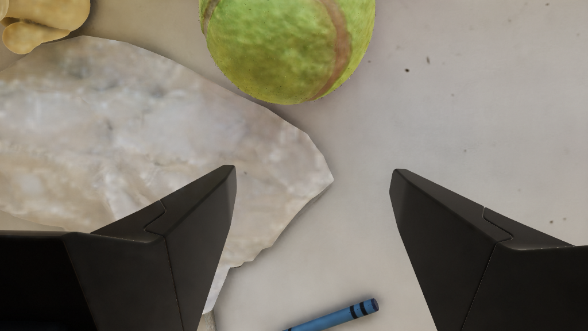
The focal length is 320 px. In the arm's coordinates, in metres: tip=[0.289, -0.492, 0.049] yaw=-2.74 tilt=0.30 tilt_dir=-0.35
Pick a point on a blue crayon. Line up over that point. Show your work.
Blue crayon: pixel (341, 315)
Going straight down, the gripper lands at: (333, 144)
Offset right in the image ≈ 0.012 m
Offset up in the image ≈ -0.106 m
Image right, in the arm's axes = (cos(yaw), sin(yaw)) = (cos(-2.74), sin(-2.74)) = (-0.920, -0.391)
Image up, in the arm's axes = (-sin(yaw), cos(yaw)) = (0.391, -0.920)
Move = offset right × image right + offset up × image up = 0.012 × (-0.920, -0.391) + (-0.106) × (0.391, -0.920) = (-0.052, 0.093) m
Goal = tip + move = (0.289, -0.492) + (-0.052, 0.093) = (0.237, -0.399) m
Length of the move = √((-0.052)² + 0.093²) = 0.107 m
Already lined up (within 0.02 m)? 0.107 ≥ 0.02, so no
